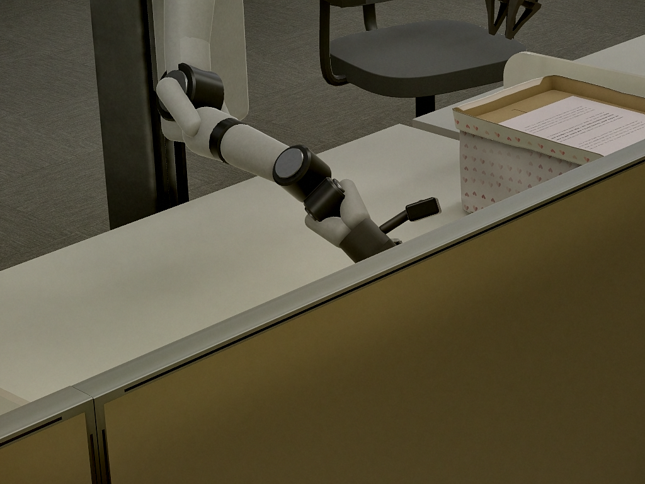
How far off is point (282, 314) from whoever took this picture? -> 6.4 ft
How far off is the cardboard box lid near (538, 94) from whoever took this picture? -> 9.7 ft
How far off is point (311, 170) from whoever took this picture? -> 7.7 ft
How far off is point (223, 152) from whoever took this picture? -> 8.1 ft
How far off is point (250, 224) from whoever took this picture? -> 9.4 ft
How far off is point (80, 367) from whoever took this picture? -> 7.9 ft
